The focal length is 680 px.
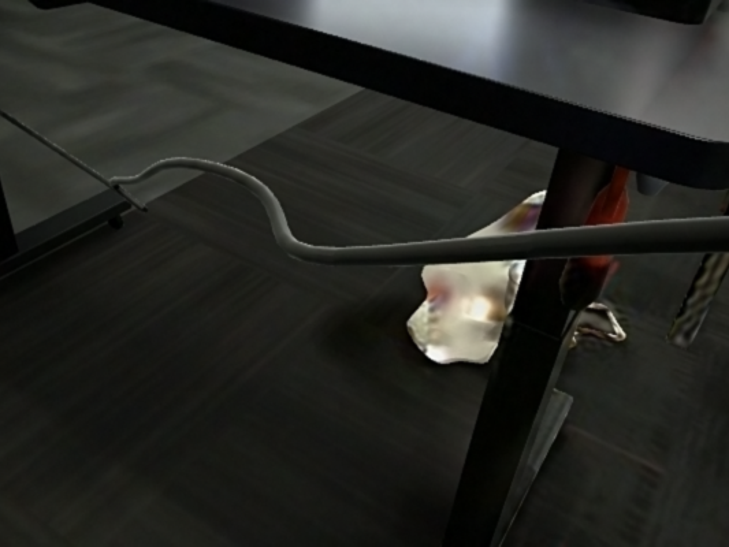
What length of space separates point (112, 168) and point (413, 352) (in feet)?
2.993

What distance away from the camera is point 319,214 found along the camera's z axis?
1.571 metres

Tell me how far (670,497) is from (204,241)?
987mm

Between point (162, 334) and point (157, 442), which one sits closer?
point (157, 442)

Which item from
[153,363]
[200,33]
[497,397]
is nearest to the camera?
[200,33]

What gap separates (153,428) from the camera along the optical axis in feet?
3.374

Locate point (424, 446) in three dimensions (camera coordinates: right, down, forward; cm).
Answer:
(9.3, 26.8, 105.4)

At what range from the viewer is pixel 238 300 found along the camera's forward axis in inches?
50.91

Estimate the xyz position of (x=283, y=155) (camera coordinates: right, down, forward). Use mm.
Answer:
(-214, -313, 1790)

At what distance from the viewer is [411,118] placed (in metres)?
2.064

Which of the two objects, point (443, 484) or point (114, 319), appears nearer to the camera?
point (443, 484)

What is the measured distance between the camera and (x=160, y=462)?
0.980 m

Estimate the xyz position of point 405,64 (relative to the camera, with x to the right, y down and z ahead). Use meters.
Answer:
(0.015, -0.078, 0.254)

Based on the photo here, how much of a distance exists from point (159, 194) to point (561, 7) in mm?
1367

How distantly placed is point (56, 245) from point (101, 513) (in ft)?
1.947

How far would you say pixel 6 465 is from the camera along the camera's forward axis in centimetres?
95.0

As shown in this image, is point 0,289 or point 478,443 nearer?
point 478,443

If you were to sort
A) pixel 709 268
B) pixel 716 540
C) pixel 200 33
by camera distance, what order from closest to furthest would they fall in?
pixel 200 33, pixel 709 268, pixel 716 540

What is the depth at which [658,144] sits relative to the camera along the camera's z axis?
221 millimetres

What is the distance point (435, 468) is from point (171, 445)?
0.397m

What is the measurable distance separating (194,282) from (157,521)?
0.527 meters

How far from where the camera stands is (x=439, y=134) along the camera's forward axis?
1988 mm

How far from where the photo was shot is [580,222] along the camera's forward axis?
0.536 metres
